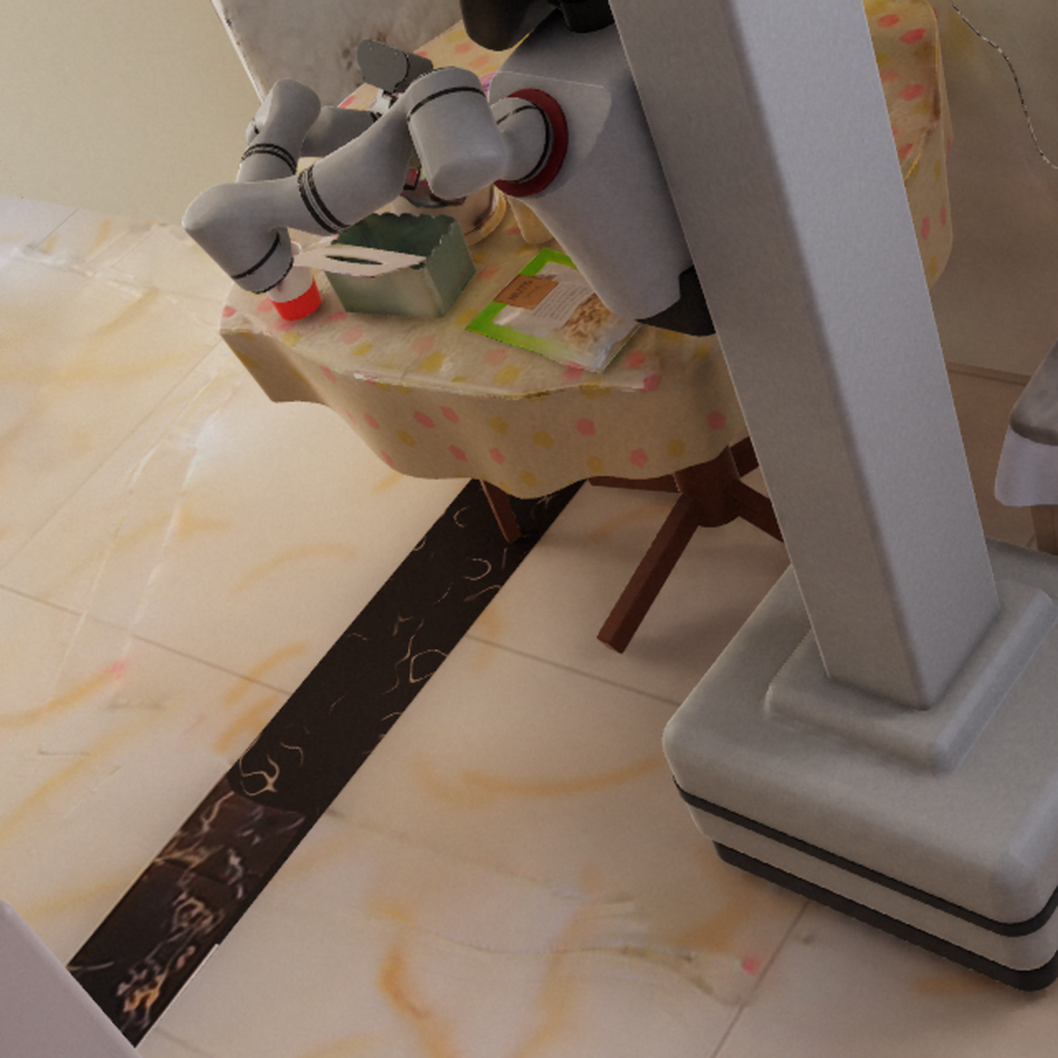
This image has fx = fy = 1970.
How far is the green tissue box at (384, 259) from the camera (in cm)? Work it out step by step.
Physical span ≈ 13.9 cm
Edges: (381, 314), (388, 211)
Span in pixels = sqrt((388 - 381)^2 + (314 - 211)^2) = 103 px
Depth = focal length * physical span / span in pixels = 1970 * 13.9 / 103 = 265.9 cm
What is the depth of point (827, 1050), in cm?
253.2
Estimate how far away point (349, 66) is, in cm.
326.3
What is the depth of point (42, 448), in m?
4.024
